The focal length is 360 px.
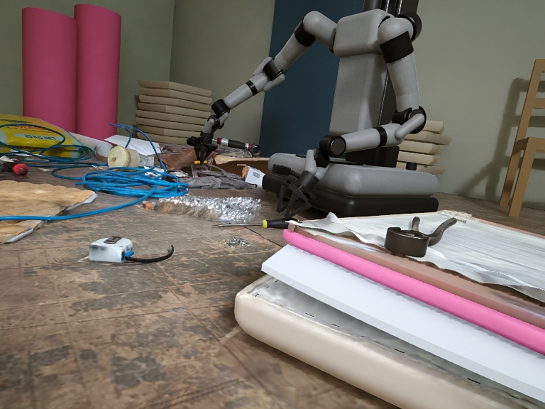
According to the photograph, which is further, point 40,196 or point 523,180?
point 523,180

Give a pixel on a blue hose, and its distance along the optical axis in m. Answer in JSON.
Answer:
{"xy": [62, 160], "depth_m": 1.650}

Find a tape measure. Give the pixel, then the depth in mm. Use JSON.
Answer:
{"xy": [105, 252], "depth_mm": 663}

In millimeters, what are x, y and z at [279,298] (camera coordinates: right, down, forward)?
(9, 119, 456)

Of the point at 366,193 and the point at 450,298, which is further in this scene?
the point at 366,193

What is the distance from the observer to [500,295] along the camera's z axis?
348 millimetres

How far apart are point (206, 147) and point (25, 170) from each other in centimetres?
68.9

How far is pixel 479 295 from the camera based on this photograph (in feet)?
1.128

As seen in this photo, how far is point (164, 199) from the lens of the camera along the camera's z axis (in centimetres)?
109.7

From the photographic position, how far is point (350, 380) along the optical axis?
385 mm

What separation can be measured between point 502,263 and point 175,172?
1.421m

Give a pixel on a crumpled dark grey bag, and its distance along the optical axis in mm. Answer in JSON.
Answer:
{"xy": [235, 180], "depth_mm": 1709}

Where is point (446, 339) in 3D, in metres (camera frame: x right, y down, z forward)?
(0.157, 0.122, 0.325)

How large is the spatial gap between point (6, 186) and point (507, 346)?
1317 mm

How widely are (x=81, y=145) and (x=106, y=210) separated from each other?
1.208 meters

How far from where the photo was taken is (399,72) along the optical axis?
107.6 cm

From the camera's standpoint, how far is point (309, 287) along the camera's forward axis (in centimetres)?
40.5

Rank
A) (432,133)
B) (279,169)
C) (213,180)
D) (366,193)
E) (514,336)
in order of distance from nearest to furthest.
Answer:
1. (514,336)
2. (279,169)
3. (366,193)
4. (213,180)
5. (432,133)

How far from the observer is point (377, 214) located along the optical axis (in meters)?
1.134

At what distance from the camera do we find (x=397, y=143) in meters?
1.123
